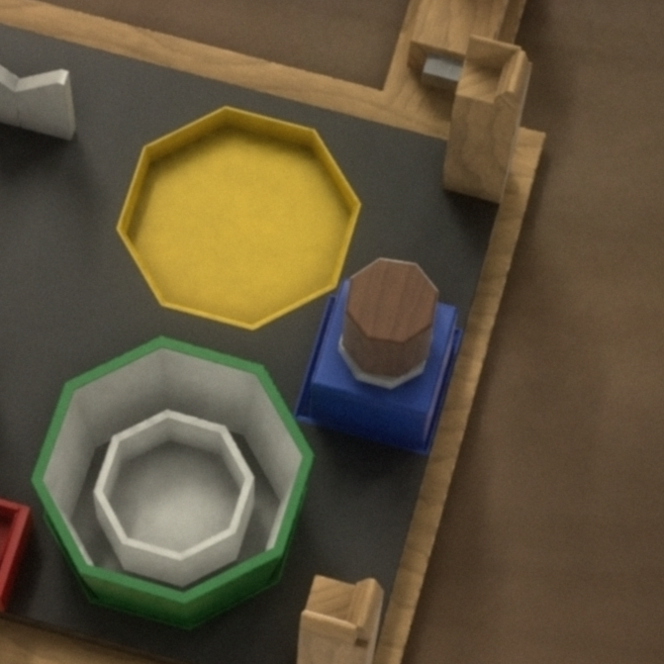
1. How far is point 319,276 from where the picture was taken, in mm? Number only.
701
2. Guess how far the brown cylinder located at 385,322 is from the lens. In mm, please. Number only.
639
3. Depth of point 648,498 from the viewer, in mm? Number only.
690
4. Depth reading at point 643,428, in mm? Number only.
696
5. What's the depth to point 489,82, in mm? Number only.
657
